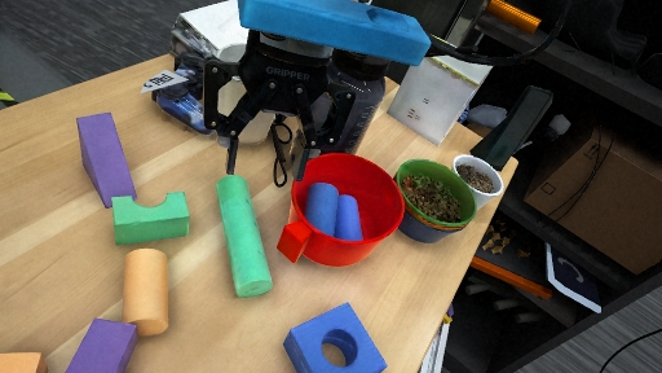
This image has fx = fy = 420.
- est. distance the long green cylinder at (242, 229) to the orange cylinder at (146, 295): 123 mm
- the orange cylinder at (146, 295) z distance from camera: 392 mm
- the long green cylinder at (242, 229) depth estimate: 476 mm
- camera-to-point at (325, 167) distance: 554 mm
